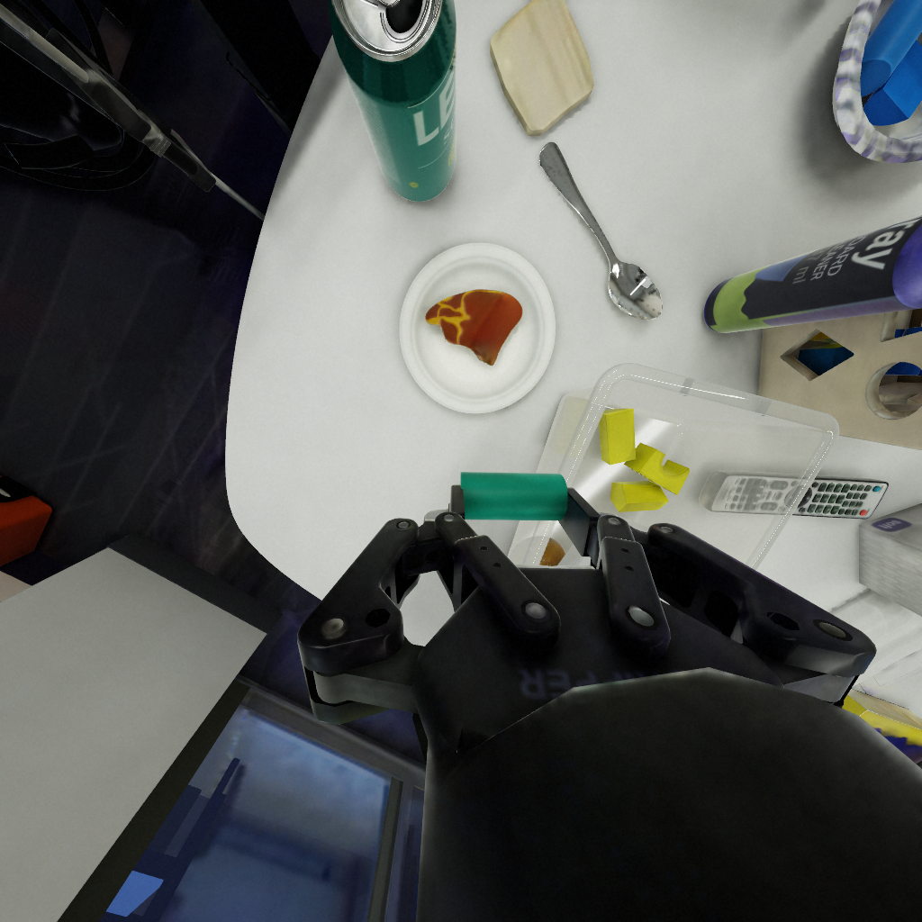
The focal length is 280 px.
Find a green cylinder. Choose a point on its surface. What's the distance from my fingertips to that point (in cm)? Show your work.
Where the fingertips would meet: pixel (511, 499), depth ≈ 17.0 cm
Green cylinder: pixel (493, 497), depth ≈ 15.3 cm
Forward = object depth - fingertip depth = 15.3 - 17.0 = -1.7 cm
Right of the fingertips ≈ -1.1 cm
Down from the fingertips ≈ -0.2 cm
Total distance = sqrt(forward^2 + right^2 + down^2) = sqrt((-1.7)^2 + (-1.1)^2 + (-0.2)^2) = 2.0 cm
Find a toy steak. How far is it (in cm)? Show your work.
Position in the image: (488, 329)
Edge pixels: (444, 298), (508, 336)
Span in pixels = sqrt((508 - 444)^2 + (336 - 298)^2) = 74 px
True span ≈ 7.0 cm
Depth = focal length * true span / span in pixels = 280 * 7.0 / 74 = 26.5 cm
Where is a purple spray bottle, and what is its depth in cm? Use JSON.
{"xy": [852, 272], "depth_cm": 17.6}
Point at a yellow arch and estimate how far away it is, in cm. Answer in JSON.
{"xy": [649, 470], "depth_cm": 30.6}
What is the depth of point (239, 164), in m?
0.82
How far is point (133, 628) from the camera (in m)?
1.00
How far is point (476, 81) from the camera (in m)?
0.23
